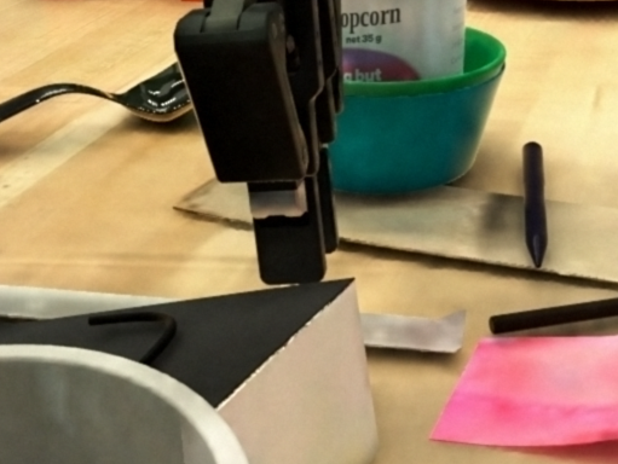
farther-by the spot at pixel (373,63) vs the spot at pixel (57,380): 12.3 inches.
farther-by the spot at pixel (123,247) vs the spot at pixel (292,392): 7.0 inches.
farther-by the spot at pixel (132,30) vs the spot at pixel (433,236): 11.7 inches.
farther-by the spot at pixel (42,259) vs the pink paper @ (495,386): 3.6 inches.
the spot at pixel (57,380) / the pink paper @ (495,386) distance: 8.8 inches.
